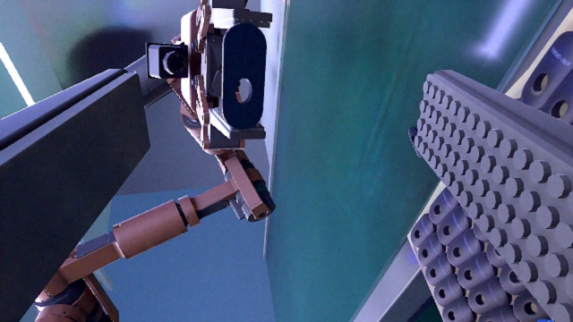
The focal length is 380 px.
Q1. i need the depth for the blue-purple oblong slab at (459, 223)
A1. 354 mm

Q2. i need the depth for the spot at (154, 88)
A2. 482 mm

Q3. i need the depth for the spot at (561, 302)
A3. 50 mm

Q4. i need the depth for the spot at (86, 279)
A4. 661 mm

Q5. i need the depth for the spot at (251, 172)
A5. 727 mm

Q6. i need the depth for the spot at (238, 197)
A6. 715 mm

